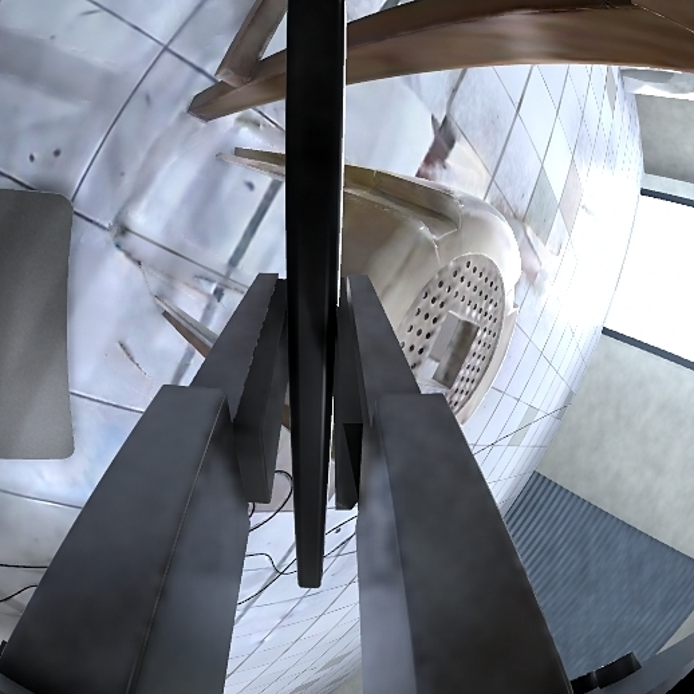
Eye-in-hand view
Measured from the camera, the point at x=202, y=659 is 2 cm away.
The depth of the point at x=105, y=273 is 51 cm.
As far as I can tell, the point at x=70, y=173 is 41 cm from the camera.
